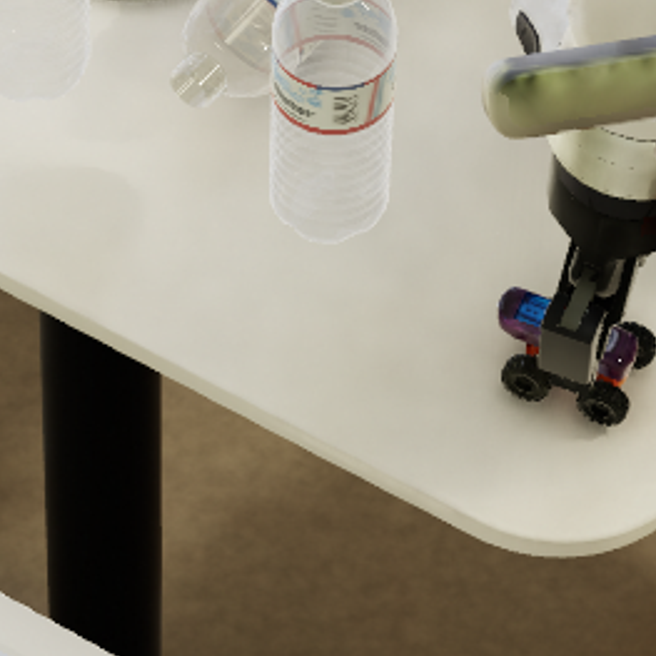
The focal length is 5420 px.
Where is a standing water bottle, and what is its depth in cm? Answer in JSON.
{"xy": [313, 93], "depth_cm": 275.8}
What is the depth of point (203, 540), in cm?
366.4
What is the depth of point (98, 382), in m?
3.09
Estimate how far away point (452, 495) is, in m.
2.77
